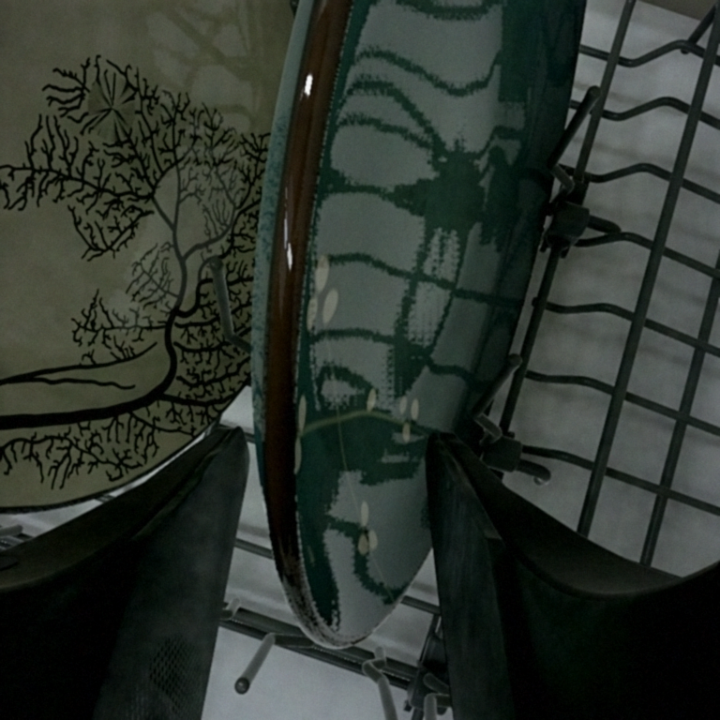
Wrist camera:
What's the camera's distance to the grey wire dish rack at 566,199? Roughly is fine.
27 cm
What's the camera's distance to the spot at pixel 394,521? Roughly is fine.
20 cm
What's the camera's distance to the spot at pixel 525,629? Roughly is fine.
8 cm
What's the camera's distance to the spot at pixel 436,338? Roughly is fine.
23 cm
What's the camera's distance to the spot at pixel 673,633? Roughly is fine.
4 cm
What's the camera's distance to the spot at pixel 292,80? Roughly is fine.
8 cm
